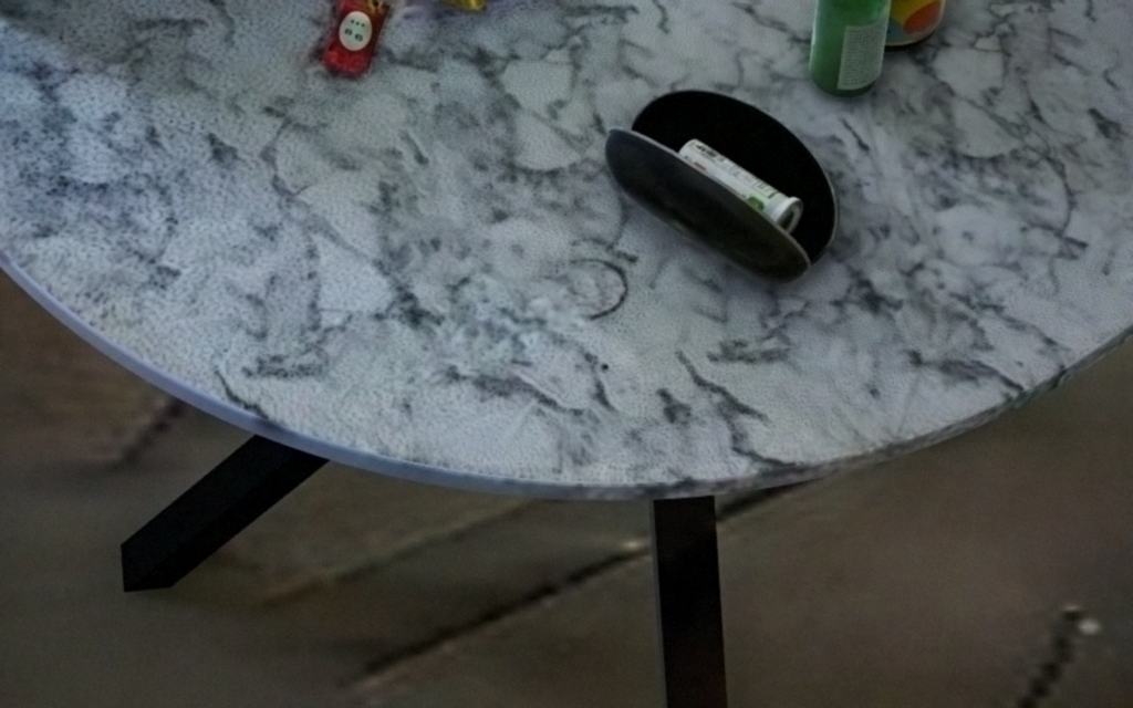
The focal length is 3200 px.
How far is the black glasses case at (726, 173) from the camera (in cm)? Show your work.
Physical size: about 16.0 cm
Opposite edges: (636, 116), (833, 241)
Size in the image = sqrt((833 - 636)^2 + (241 - 116)^2) = 233 px
Depth = focal length * physical size / size in the image = 3200 * 16.0 / 233 = 219.7 cm
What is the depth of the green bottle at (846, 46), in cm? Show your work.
Physical size: about 5.0 cm
Opposite edges: (811, 42), (884, 51)
Size in the image = sqrt((884 - 811)^2 + (51 - 42)^2) = 74 px
Depth = focal length * physical size / size in the image = 3200 * 5.0 / 74 = 216.2 cm
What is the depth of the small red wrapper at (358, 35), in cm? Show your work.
Physical size: about 3.1 cm
Opposite edges: (334, 27), (376, 42)
Size in the image = sqrt((376 - 334)^2 + (42 - 27)^2) = 45 px
Depth = focal length * physical size / size in the image = 3200 * 3.1 / 45 = 220.4 cm
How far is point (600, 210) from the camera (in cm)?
211.7
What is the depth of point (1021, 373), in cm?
204.6
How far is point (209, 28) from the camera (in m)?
2.21
